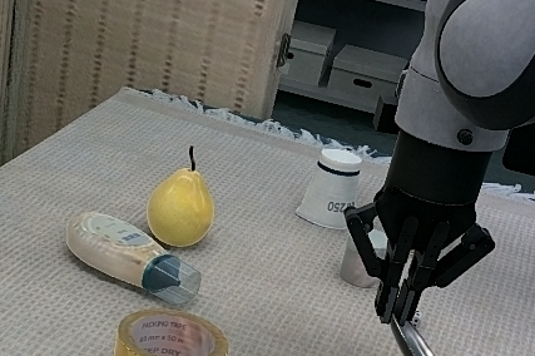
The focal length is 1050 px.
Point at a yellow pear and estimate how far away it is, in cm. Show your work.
Pixel: (184, 197)
Edges: (163, 182), (211, 222)
Apparent size = √((211 - 163)² + (222 - 182)²) = 62 px
True size ≈ 7.0 cm
Distance = focal length × true size / apparent size = 1050 × 7.0 / 62 = 118.5 cm
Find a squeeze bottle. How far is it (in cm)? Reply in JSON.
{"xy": [90, 240], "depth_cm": 108.5}
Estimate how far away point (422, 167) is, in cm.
81.9
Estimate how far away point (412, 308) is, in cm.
90.7
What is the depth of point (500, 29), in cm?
64.2
